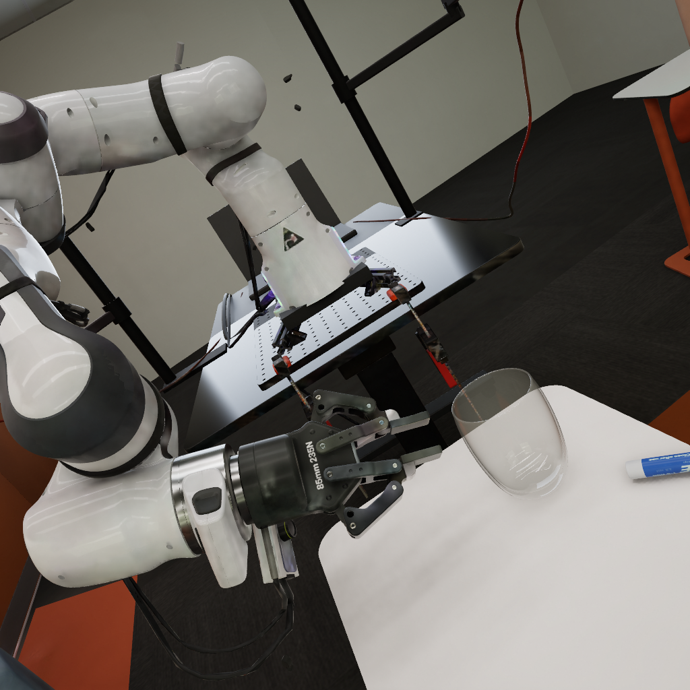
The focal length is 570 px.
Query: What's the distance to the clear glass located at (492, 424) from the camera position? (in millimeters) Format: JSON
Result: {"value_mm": 507}
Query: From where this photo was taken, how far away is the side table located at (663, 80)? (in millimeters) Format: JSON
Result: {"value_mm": 1677}
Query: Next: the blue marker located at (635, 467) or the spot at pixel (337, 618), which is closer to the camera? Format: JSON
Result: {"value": "blue marker located at (635, 467)"}
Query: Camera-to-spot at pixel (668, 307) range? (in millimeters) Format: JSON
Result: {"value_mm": 1837}
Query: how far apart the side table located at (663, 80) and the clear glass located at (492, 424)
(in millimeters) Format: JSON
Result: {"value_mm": 1650}
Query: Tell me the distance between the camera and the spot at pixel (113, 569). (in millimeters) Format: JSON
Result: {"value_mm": 467}
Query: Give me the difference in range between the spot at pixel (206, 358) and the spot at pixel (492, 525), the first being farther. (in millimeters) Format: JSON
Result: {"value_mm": 684}
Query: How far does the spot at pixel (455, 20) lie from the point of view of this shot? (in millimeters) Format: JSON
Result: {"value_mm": 1067}
